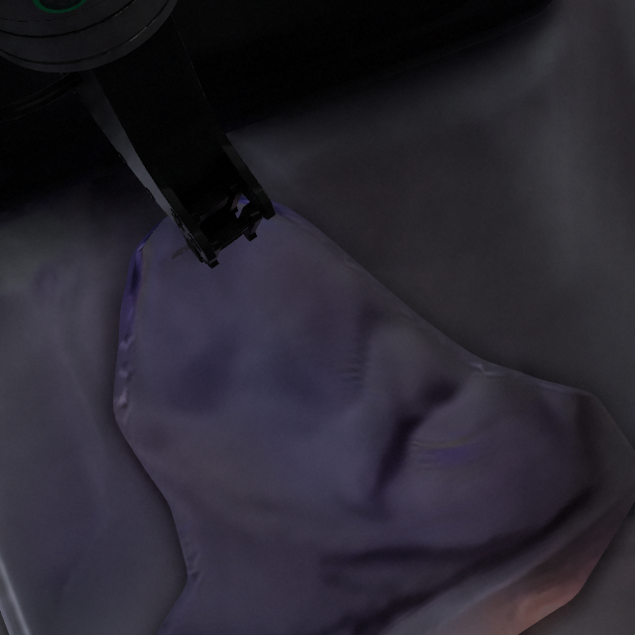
distance from camera to the spot at (494, 425)?
A: 50.3 centimeters B: 29.2 centimeters
Answer: A: 50.3 centimeters
distance from camera to the spot at (268, 225)?
A: 32.9 centimeters B: 52.4 centimeters C: 13.0 centimeters D: 20.7 centimeters
Answer: B: 52.4 centimeters
distance from camera to the spot at (619, 385)?
A: 19.6 centimeters B: 52.4 centimeters C: 32.1 centimeters
Answer: B: 52.4 centimeters
distance from camera to the spot at (341, 618)?
A: 151.8 centimeters B: 46.3 centimeters C: 102.2 centimeters D: 68.8 centimeters
Answer: B: 46.3 centimeters
distance from camera to the spot at (69, 501)?
A: 48.0 centimeters B: 21.8 centimeters C: 9.9 centimeters
Answer: A: 48.0 centimeters
distance from camera to the spot at (360, 250)?
A: 13.3 centimeters B: 26.8 centimeters C: 54.0 centimeters D: 6.6 centimeters
Answer: C: 54.0 centimeters
Depth reading at the spot at (445, 332)?
A: 52.7 centimeters B: 91.8 centimeters
Answer: A: 52.7 centimeters
dist the spot at (619, 385) to the spot at (341, 618)?
A: 21.4 centimeters B: 13.7 centimeters
Answer: B: 13.7 centimeters
